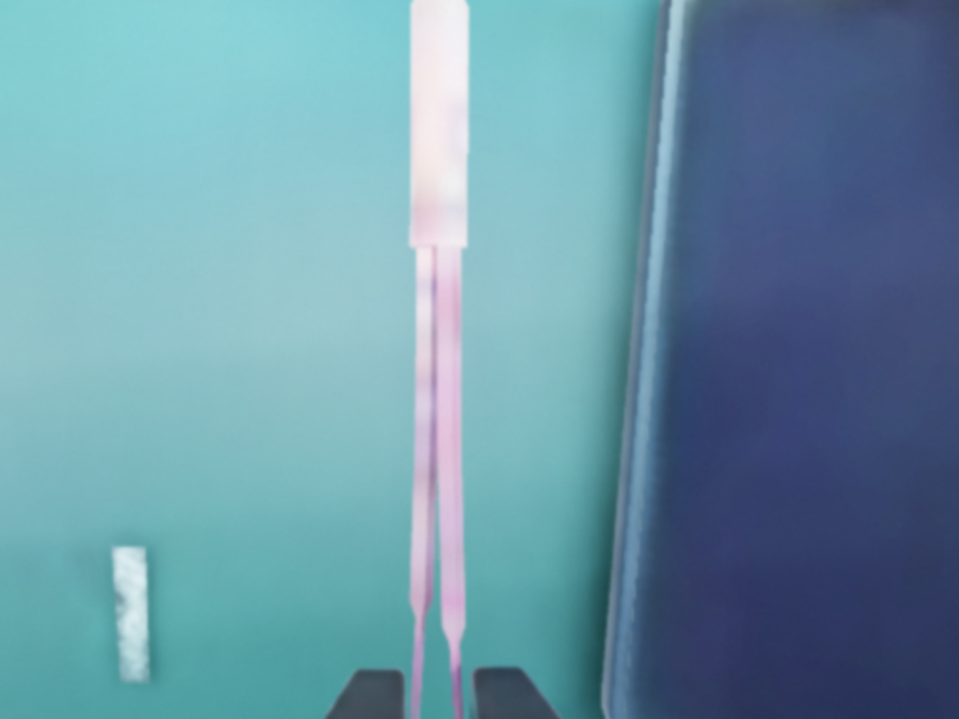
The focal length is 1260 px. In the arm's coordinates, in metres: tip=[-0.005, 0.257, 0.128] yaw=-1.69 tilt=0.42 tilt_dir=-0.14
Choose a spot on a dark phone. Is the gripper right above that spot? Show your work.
Dark phone: at (910, 133)
Spot straight below the gripper: (398, 486)
Offset right in the image: about 0.095 m
Offset up in the image: about 0.069 m
Image right, in the arm's axes = (cos(yaw), sin(yaw)) = (cos(-1.69), sin(-1.69)) = (-0.119, -0.993)
Image up, in the arm's axes = (-sin(yaw), cos(yaw)) = (0.993, -0.119)
Move = offset right * image right + offset up * image up = 0.095 * (-0.119, -0.993) + 0.069 * (0.993, -0.119) = (0.057, -0.103) m
Goal = tip + move = (-0.005, 0.257) + (0.057, -0.103) = (0.052, 0.154) m
Length of the move = sqrt(0.057^2 + (-0.103)^2) = 0.118 m
Lined up (within 0.02 m)? 0.118 >= 0.02, so no
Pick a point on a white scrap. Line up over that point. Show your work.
White scrap: at (131, 627)
Spot straight below the gripper: (398, 486)
Offset right in the image: about -0.054 m
Offset up in the image: about -0.029 m
Image right, in the arm's axes = (cos(yaw), sin(yaw)) = (cos(-1.69), sin(-1.69)) = (-0.119, -0.993)
Image up, in the arm's axes = (-sin(yaw), cos(yaw)) = (0.993, -0.119)
Move = offset right * image right + offset up * image up = -0.054 * (-0.119, -0.993) + (-0.029) * (0.993, -0.119) = (-0.022, 0.057) m
Goal = tip + move = (-0.005, 0.257) + (-0.022, 0.057) = (-0.027, 0.314) m
Length of the move = sqrt((-0.022)^2 + 0.057^2) = 0.061 m
Lined up to begin with (within 0.02 m)? 0.061 >= 0.02, so no
